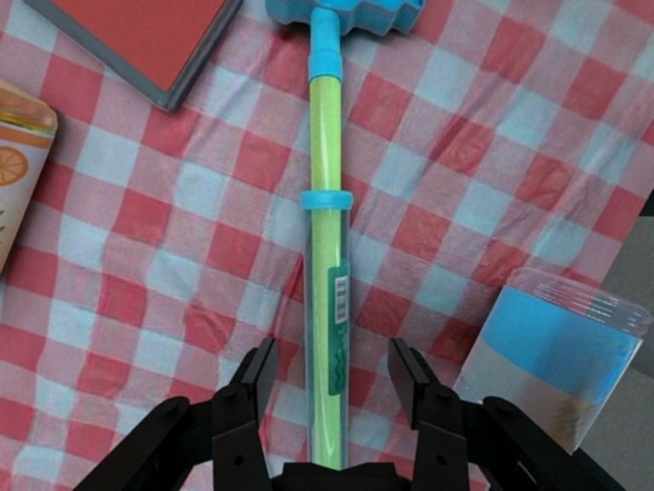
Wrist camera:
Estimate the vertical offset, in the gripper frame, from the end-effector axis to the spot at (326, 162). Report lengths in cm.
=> Move the gripper 11 cm up.
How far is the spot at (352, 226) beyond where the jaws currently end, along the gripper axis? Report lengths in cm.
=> Something like 4 cm.
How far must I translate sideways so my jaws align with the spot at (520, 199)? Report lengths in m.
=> About 0.13 m right, I think.
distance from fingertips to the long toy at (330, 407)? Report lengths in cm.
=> 4 cm.
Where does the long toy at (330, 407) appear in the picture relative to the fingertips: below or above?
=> In the picture, the long toy at (330, 407) is below the fingertips.
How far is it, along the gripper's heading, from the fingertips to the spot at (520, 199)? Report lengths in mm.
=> I'd say 39 mm.
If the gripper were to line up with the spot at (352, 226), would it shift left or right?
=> Easy: right.
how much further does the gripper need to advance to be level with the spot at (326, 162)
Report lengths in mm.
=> It's 13 mm.
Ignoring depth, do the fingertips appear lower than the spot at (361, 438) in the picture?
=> No.
